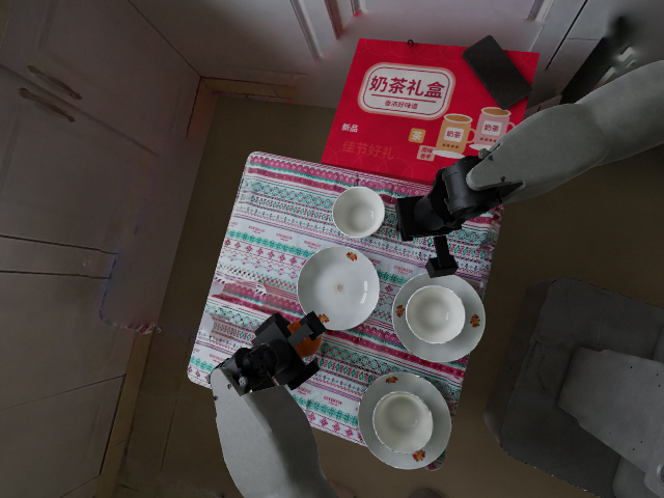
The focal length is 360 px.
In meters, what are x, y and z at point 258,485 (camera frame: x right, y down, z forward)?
(-0.091, 0.294, 0.451)

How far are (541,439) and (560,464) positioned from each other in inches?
2.76

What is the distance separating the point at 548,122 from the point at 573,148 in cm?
4.3

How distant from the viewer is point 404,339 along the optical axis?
2.378 ft

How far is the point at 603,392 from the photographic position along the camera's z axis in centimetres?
77.0

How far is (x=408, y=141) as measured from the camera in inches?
32.04

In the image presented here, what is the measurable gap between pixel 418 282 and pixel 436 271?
0.589 feet

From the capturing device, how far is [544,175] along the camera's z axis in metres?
0.433

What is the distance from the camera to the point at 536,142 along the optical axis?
1.444 feet

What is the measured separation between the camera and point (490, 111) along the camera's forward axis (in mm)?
788

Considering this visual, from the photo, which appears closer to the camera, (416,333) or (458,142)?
(416,333)

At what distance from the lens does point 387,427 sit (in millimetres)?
707

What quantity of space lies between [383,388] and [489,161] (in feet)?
1.634

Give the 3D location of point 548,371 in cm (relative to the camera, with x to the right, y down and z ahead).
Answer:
(57.0, 32.4, 95.2)

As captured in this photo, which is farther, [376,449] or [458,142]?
[458,142]

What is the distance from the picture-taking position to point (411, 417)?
71.6cm
